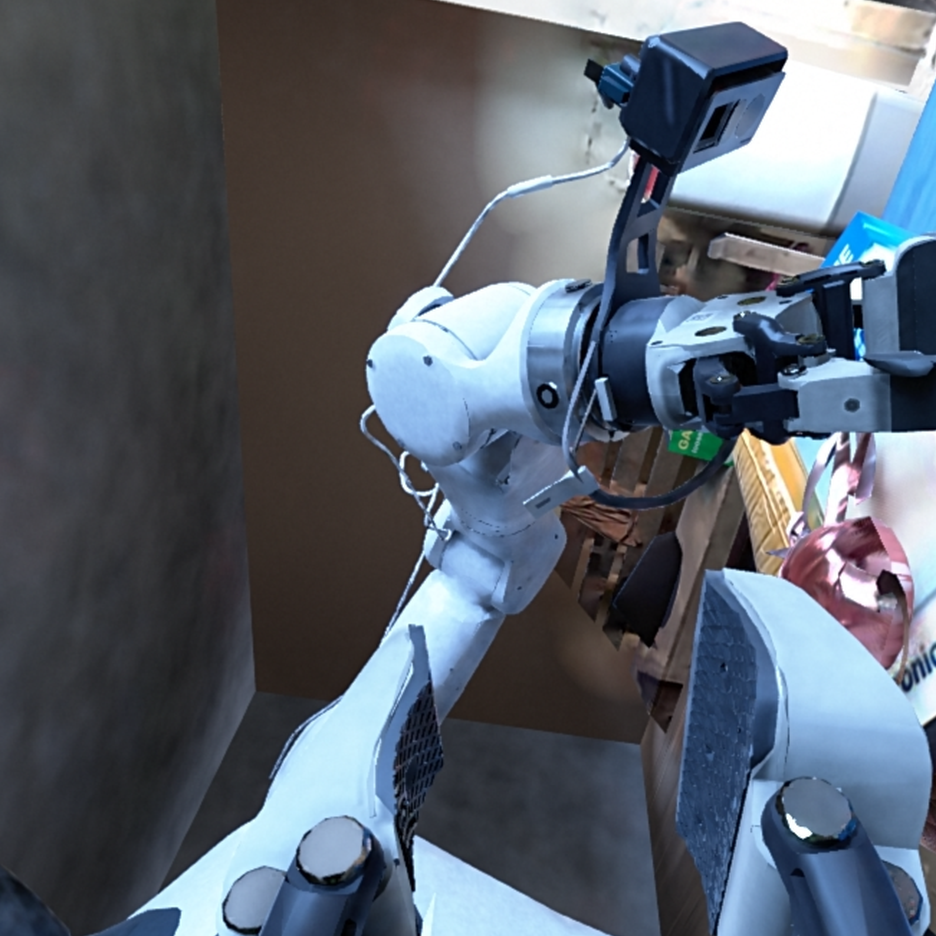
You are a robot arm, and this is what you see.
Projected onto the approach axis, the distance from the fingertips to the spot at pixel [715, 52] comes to 206 millimetres.
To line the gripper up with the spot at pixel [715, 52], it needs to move 58 millimetres right.
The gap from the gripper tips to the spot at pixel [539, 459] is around 300 millimetres.
